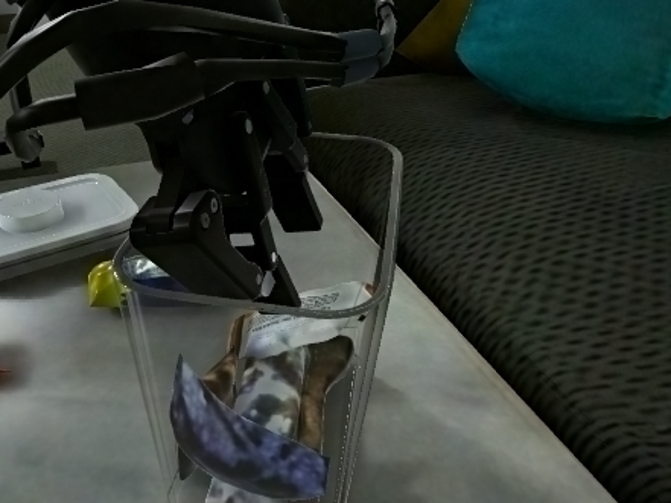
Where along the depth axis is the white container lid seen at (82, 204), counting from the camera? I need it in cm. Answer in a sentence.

The camera depth at the white container lid seen at (82, 204) is 50.2 centimeters.

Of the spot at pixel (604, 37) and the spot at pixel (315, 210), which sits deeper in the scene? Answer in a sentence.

Of the spot at pixel (604, 37) and the spot at pixel (315, 210), the one with the larger depth is the spot at pixel (604, 37).

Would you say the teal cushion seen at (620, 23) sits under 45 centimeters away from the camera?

no

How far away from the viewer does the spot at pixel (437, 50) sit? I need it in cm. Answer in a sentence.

The distance from the camera to the spot at pixel (437, 50) is 100.2 centimeters.

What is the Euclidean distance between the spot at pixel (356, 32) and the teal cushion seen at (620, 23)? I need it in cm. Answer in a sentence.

Measured in 3D, the distance from the spot at pixel (356, 32) to the teal cushion seen at (620, 23) is 71.4 centimeters.

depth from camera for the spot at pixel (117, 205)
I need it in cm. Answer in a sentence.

The distance from the camera to the spot at pixel (117, 205) is 50.2 centimeters.

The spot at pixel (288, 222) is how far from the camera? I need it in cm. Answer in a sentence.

From where the picture was taken, the spot at pixel (288, 222) is about 32.7 centimeters away.

